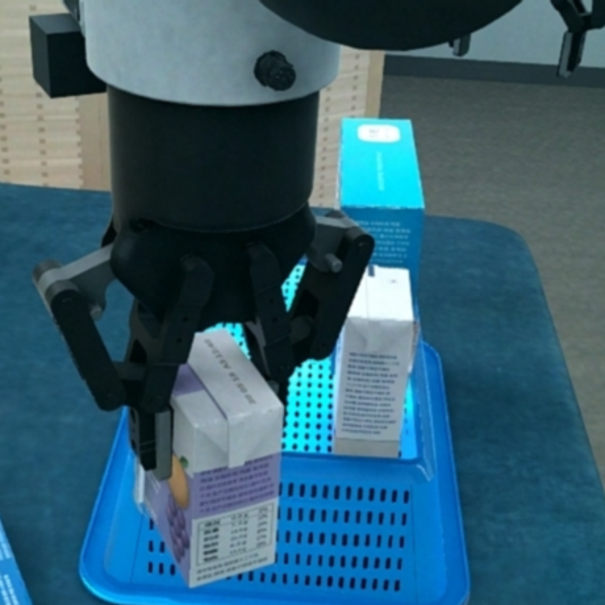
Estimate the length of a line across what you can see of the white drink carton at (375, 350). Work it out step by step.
Physical size: about 12.2 cm
Edge pixels: (357, 456), (390, 268)
Apparent size = sqrt((390 - 357)^2 + (456 - 268)^2) = 191 px
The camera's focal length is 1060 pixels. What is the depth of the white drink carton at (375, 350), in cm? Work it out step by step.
Distance from the camera = focal length * physical size / apparent size = 1060 * 12.2 / 191 = 67.7 cm
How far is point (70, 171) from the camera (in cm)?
163.5
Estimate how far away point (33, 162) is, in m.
1.617
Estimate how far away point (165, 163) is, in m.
0.353
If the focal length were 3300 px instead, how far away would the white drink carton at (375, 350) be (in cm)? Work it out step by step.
Distance from the camera = focal length * physical size / apparent size = 3300 * 12.2 / 191 = 210.8 cm
